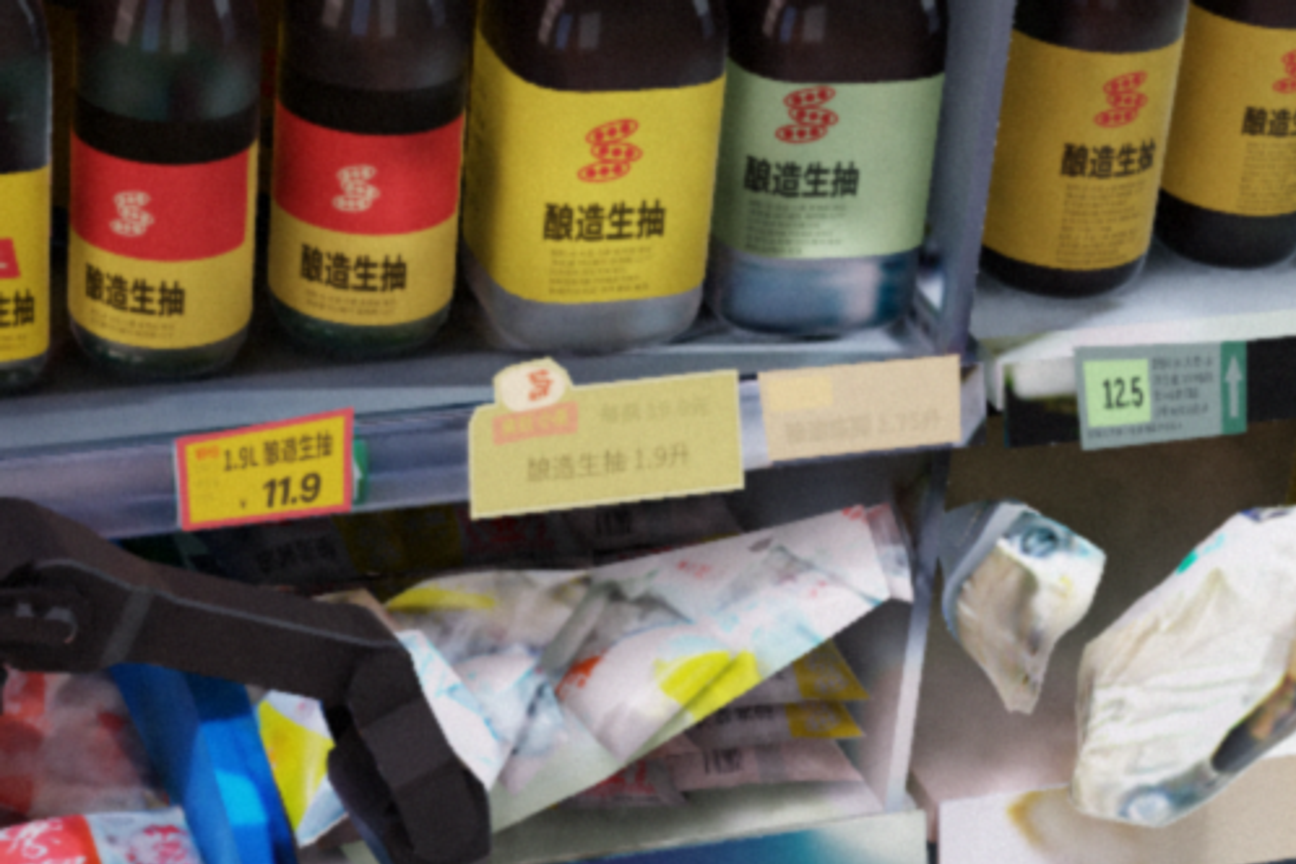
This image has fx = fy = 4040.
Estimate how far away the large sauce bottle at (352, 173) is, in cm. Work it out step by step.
Actual size ≈ 10.0 cm
Edges: (273, 170), (460, 179)
Size in pixels = √((460 − 273)² + (179 − 170)²) = 187 px
Distance from the camera = focal length × actual size ÷ size in pixels = 4040 × 10.0 ÷ 187 = 216.0 cm
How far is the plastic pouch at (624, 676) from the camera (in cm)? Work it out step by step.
Actual size ≈ 8.5 cm
Edges: (579, 720), (686, 618)
Size in pixels = √((686 − 579)² + (720 − 618)²) = 148 px
Distance from the camera = focal length × actual size ÷ size in pixels = 4040 × 8.5 ÷ 148 = 232.0 cm
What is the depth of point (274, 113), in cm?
227.8
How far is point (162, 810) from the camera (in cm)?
225.2
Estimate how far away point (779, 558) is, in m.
2.320
